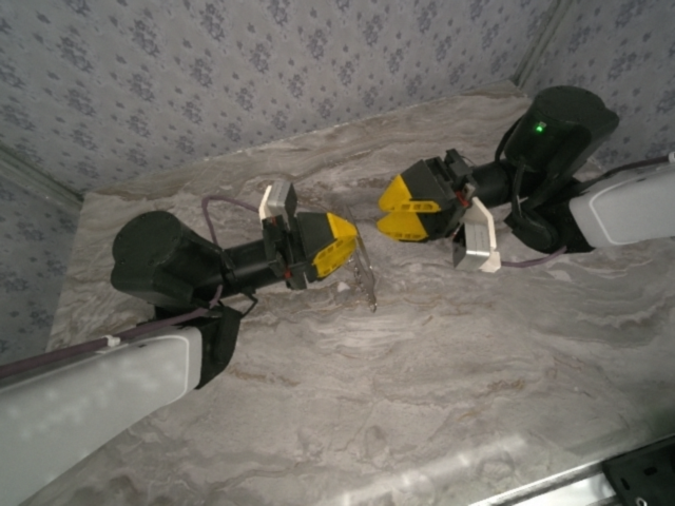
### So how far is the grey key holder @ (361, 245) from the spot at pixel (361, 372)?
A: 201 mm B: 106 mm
A: 201 mm

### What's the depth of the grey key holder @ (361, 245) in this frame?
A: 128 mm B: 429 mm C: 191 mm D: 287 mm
D: 287 mm

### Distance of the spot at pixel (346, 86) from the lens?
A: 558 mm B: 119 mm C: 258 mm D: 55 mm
A: 558 mm

